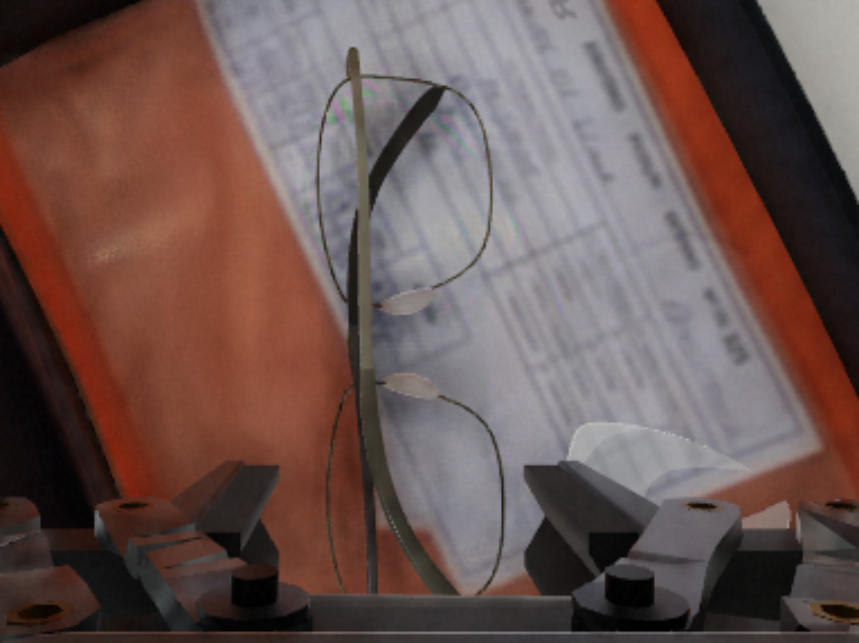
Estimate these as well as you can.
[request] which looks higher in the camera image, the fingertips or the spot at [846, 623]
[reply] The fingertips
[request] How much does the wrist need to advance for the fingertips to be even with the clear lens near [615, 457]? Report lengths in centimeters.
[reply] 1.4 centimeters
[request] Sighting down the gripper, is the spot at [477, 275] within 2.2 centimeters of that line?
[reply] Nope
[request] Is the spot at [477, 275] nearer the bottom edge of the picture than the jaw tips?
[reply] Nope
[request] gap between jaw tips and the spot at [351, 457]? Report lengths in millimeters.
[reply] 23 millimeters
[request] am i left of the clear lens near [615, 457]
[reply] Yep
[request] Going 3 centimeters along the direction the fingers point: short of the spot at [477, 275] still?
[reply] Nope
